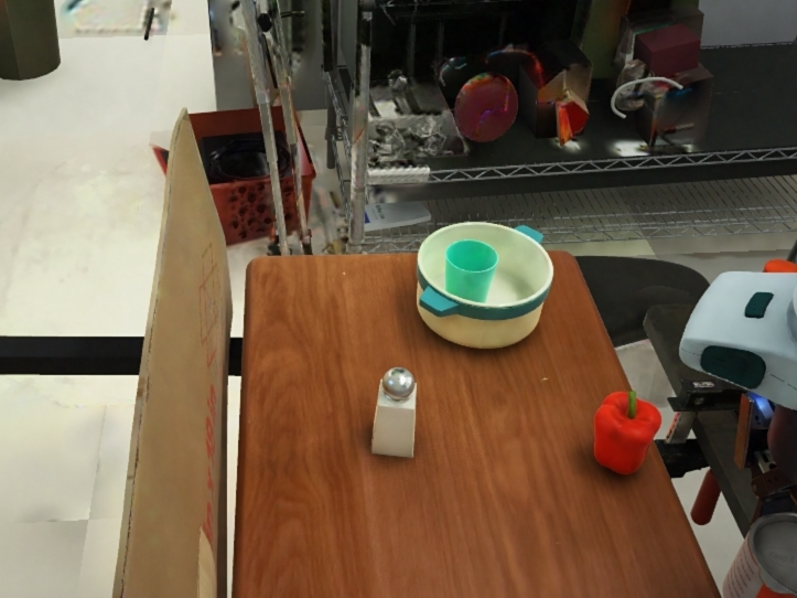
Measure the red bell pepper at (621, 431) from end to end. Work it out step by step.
Real size ≈ 6.1 cm
Endpoints: (605, 466), (638, 399)
Apparent size = √((638 - 605)² + (466 - 399)²) = 75 px
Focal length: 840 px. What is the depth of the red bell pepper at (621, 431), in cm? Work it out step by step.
Distance from the camera = focal length × real size / apparent size = 840 × 6.1 / 75 = 68.3 cm
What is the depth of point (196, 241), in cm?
78.7
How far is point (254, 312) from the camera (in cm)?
82.6
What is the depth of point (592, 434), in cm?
71.0
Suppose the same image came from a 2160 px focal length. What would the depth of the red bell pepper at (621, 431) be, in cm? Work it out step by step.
Distance from the camera = focal length × real size / apparent size = 2160 × 6.1 / 75 = 175.7 cm
